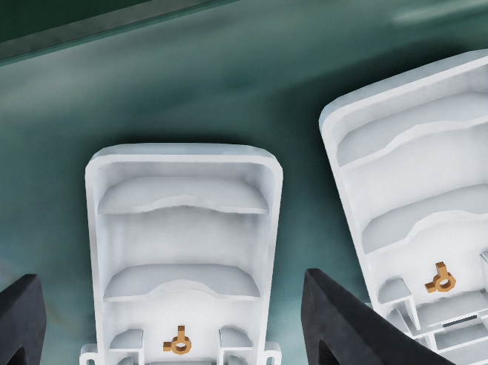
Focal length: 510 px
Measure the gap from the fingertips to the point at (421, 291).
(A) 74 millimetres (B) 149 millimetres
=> (A) 74 millimetres
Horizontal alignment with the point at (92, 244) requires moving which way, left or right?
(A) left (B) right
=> (A) left
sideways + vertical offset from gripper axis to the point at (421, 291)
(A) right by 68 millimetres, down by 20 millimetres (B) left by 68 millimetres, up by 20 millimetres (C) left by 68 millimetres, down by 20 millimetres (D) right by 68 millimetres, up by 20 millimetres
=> (A) right by 68 millimetres, down by 20 millimetres
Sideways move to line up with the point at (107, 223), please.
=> left by 16 millimetres
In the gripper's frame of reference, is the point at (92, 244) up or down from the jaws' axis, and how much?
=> up by 7 millimetres
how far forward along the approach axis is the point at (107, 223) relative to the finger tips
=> 16 millimetres
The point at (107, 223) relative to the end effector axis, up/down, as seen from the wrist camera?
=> up by 8 millimetres
